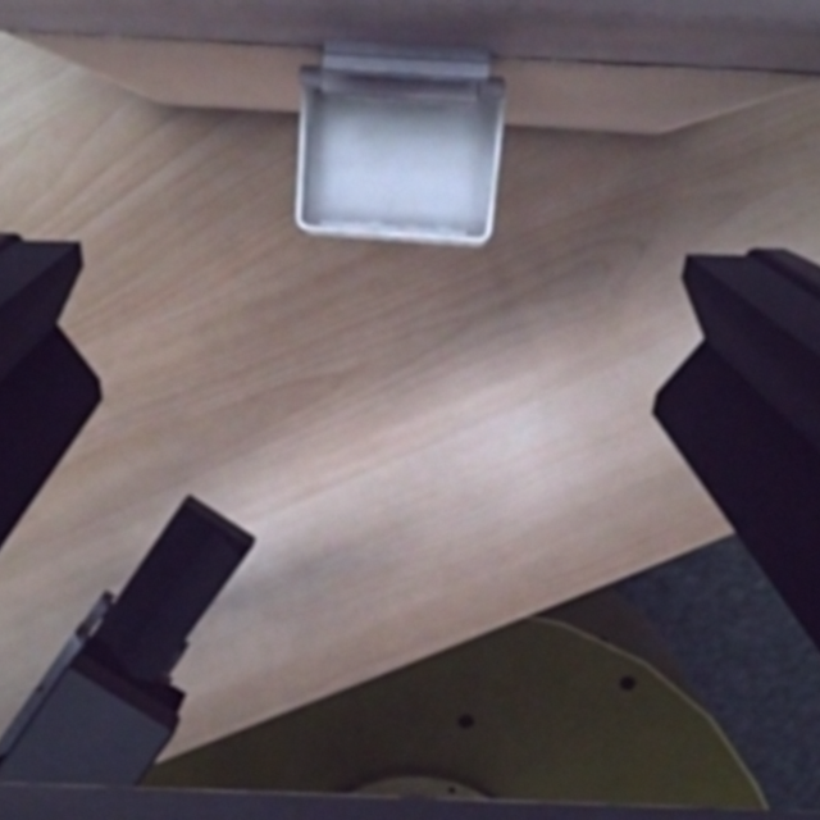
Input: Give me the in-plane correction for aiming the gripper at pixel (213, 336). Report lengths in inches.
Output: 2.3 in left; 2.9 in down
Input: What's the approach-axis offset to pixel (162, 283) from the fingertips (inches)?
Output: about 7.0 in
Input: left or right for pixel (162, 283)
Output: left
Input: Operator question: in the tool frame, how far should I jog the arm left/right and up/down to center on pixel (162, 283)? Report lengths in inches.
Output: 3.1 in left; 2.2 in down
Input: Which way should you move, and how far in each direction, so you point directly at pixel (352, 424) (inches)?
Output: 0.2 in left; 4.2 in down
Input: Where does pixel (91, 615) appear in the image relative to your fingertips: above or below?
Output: below
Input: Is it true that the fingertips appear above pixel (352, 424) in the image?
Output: yes
